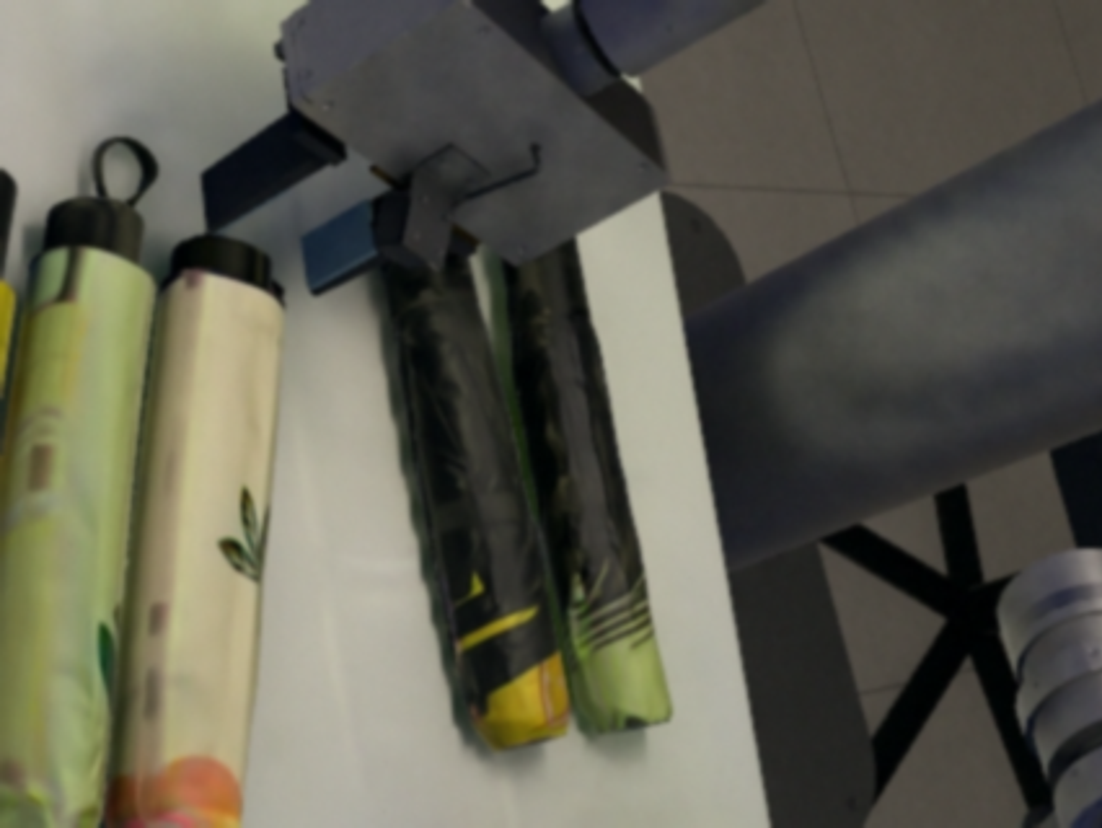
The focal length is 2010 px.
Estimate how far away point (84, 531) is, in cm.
75.8
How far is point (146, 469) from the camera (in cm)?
80.4
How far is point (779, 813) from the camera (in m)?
1.48
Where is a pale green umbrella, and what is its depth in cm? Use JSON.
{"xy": [76, 216], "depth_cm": 82.3}
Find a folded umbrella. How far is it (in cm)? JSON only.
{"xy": [472, 534], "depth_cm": 90.5}
